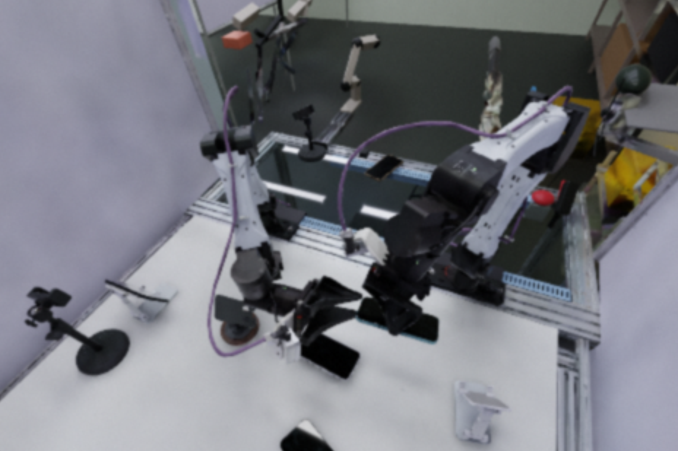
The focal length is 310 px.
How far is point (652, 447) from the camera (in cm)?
47.4
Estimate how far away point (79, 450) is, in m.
0.616
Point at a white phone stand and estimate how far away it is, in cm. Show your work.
Location: (472, 419)
Opposite edges: (482, 385), (482, 445)
Size in pixels = 445 − 385 = 60 px
Physical size ≈ 11.2 cm
Depth = focal length × physical size ÷ size in pixels = 310 × 11.2 ÷ 60 = 57.9 cm
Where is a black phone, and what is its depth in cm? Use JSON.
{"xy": [311, 447], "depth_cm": 59.1}
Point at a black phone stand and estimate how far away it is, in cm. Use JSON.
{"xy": [105, 356], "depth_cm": 71.6}
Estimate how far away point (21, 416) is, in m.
0.662
